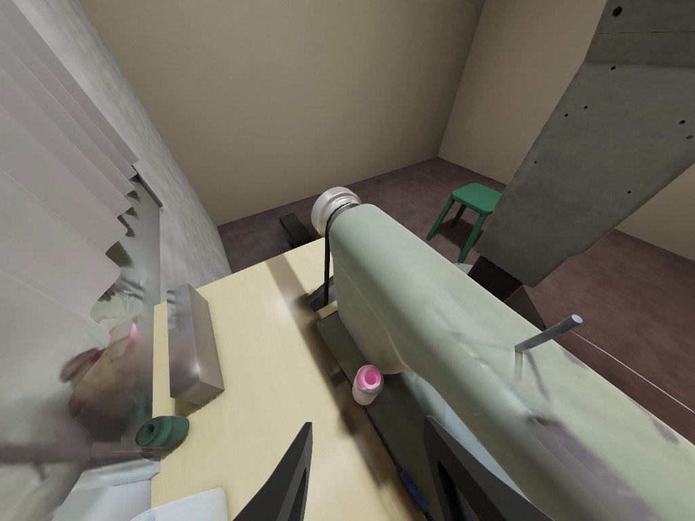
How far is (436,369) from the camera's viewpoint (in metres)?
0.16

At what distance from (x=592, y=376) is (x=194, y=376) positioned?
39.4 centimetres

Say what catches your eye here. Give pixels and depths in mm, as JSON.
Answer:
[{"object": "pink thread spool", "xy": [368, 386], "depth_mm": 219}, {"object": "sewing machine handwheel", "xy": [332, 197], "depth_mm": 285}, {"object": "rectangular box", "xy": [191, 386], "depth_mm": 260}, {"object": "dark green thread spool", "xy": [151, 430], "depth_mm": 249}]

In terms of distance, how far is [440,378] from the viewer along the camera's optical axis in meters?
0.16

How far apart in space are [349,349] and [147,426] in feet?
0.89

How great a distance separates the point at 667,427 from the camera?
116 millimetres

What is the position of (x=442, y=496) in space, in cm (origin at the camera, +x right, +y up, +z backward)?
(3.6, -9.1, -7.7)

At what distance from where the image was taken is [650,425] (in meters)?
0.11

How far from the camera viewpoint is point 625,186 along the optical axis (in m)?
0.31

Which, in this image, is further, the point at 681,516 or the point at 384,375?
the point at 384,375

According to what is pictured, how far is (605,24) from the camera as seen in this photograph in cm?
26.0

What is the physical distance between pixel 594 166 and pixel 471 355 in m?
0.43

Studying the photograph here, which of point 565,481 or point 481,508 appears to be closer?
point 481,508

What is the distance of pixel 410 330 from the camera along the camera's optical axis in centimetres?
17.4

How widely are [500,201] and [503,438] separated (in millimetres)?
495

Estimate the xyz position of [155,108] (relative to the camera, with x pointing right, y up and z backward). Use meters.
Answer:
(-1.216, 0.966, -1.275)

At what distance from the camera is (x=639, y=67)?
0.27 metres

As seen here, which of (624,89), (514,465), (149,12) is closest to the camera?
(514,465)
